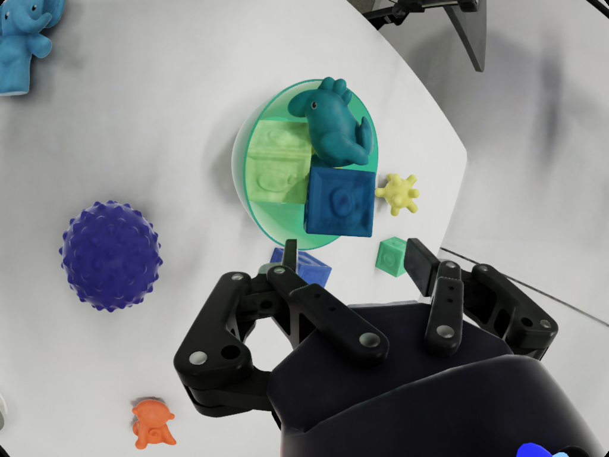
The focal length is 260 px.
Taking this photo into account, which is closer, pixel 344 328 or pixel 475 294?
pixel 344 328

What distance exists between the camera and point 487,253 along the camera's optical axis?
623 millimetres

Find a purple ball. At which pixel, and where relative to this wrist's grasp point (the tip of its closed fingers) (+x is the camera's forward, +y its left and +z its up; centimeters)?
(108, 278), offset (-3.8, 15.5, -2.0)

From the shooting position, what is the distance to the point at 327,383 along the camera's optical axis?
6.0 centimetres

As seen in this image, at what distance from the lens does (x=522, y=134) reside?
1.811 ft

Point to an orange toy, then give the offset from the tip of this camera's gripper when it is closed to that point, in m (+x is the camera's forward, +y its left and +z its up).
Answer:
(146, 428), offset (0.066, 0.246, -0.261)

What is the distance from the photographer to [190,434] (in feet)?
1.086

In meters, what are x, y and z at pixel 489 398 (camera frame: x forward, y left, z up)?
(0.026, -0.028, -0.026)

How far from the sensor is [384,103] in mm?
360

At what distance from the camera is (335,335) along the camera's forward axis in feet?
0.234

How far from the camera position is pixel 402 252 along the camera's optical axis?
437 mm

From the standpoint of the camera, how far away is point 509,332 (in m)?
0.072

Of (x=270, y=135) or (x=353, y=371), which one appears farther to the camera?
(x=270, y=135)

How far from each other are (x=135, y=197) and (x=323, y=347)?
0.210 metres

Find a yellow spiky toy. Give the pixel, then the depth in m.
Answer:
[401,191], 0.380 m

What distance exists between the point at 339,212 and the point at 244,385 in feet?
0.514

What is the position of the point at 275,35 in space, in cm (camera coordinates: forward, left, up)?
(22.1, 3.1, 20.4)

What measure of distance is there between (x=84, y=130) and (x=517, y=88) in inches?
40.31

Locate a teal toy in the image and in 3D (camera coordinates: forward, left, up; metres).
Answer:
(330,112), at (0.182, -0.020, 0.088)

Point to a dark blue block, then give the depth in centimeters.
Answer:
(326,207), 20.5 centimeters

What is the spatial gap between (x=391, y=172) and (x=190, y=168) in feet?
1.086

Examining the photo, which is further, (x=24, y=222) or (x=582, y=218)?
(x=582, y=218)
